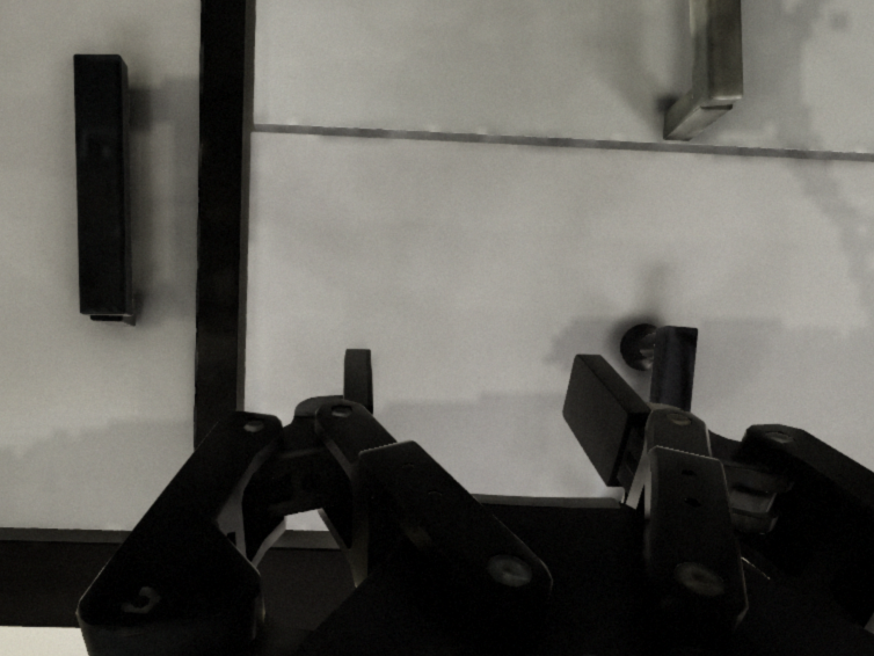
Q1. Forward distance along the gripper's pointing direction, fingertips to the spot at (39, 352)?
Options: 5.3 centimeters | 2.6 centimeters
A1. 5.3 centimeters

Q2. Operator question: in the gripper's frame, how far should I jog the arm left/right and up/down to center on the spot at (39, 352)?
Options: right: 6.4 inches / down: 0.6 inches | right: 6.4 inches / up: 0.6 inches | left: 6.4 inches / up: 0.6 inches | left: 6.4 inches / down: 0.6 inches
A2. left: 6.4 inches / down: 0.6 inches

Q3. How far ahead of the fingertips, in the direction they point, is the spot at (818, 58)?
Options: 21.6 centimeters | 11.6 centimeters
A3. 11.6 centimeters

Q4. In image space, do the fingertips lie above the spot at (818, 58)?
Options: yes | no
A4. no

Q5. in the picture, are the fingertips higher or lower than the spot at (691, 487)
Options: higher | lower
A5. higher

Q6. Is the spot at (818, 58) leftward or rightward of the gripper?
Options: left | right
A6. right

